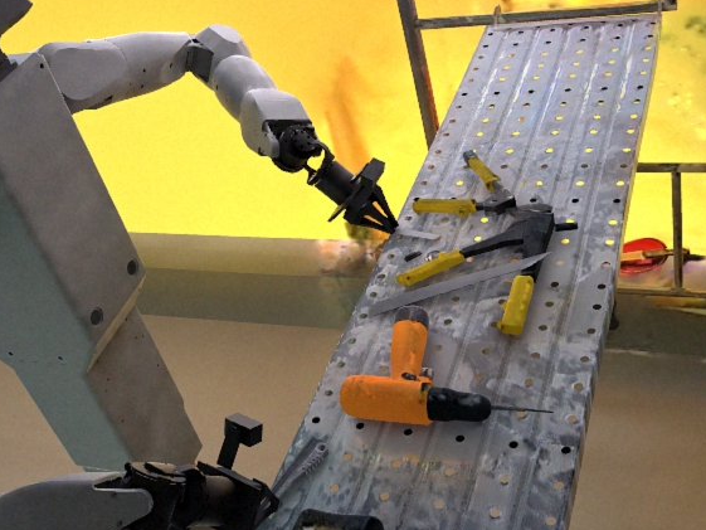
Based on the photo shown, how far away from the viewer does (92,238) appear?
1420 millimetres

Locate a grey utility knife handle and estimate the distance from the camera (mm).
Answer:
[303, 466], 1207 mm

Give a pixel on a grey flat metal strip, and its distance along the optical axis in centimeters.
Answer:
(390, 305), 142.3 centimeters

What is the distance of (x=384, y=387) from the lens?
122.1cm

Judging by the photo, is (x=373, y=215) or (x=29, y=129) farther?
(x=373, y=215)

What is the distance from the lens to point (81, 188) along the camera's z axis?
54.78 inches

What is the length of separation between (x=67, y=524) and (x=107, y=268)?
1.890 ft

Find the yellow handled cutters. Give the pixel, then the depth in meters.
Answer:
(425, 205), 1.568 meters

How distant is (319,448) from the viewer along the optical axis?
1.231m

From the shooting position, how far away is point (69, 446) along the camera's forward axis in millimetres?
1675

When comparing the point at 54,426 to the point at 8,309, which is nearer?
the point at 8,309

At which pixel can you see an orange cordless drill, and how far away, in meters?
(393,392), 1.213 meters

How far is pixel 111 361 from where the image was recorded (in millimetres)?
1569

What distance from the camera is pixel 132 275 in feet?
4.996

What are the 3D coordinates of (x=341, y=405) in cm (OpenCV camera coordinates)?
(-1.5, 19.2, 124.3)

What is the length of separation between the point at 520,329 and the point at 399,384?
8.18 inches

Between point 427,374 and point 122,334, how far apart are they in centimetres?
61.1

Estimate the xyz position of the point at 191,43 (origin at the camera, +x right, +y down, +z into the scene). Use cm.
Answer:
(-31.8, -43.8, 179.8)

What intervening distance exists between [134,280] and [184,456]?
1.455 ft

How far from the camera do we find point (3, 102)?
4.057 feet

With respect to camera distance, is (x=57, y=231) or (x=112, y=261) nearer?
(x=57, y=231)
